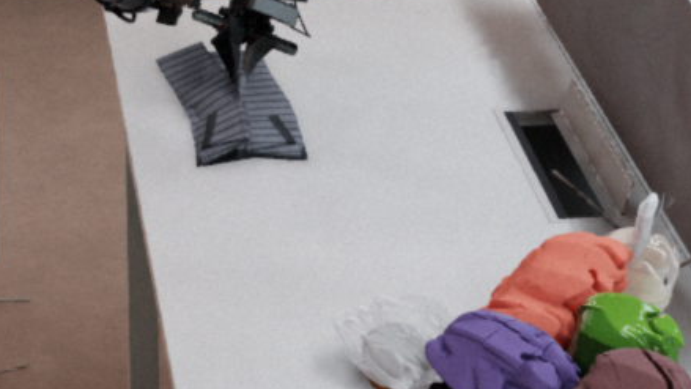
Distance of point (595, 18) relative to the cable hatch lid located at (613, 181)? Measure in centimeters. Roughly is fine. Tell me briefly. Just about 33cm.
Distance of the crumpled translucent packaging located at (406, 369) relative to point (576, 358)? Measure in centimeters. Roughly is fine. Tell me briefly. Just about 20cm.
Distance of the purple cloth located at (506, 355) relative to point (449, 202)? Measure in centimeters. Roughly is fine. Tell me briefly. Just about 62cm.
